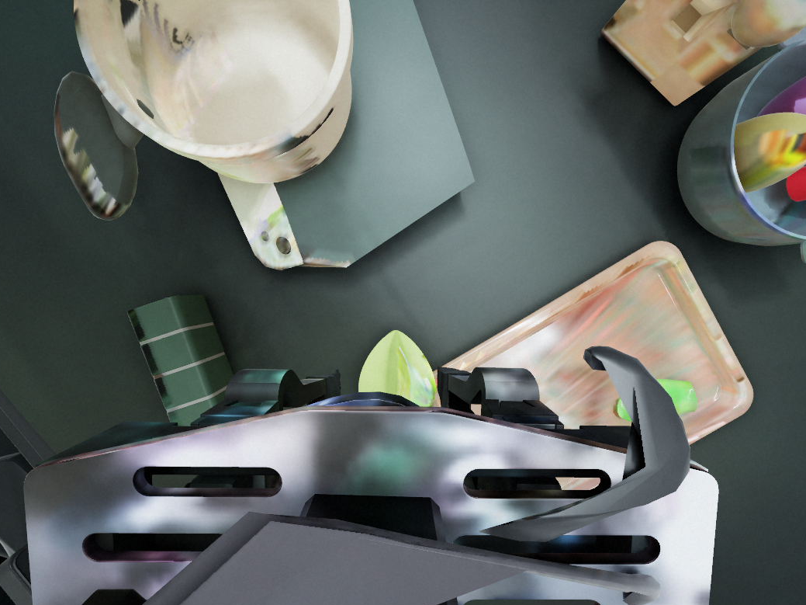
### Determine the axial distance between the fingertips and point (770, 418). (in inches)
2.4 in.

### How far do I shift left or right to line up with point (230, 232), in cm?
Left by 12.3 cm.

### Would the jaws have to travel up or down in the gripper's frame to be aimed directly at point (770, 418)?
Down.

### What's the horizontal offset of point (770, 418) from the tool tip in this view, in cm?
Right by 30.1 cm.

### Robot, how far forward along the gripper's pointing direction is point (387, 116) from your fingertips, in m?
0.030 m.

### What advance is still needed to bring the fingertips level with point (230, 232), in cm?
6.4 cm.

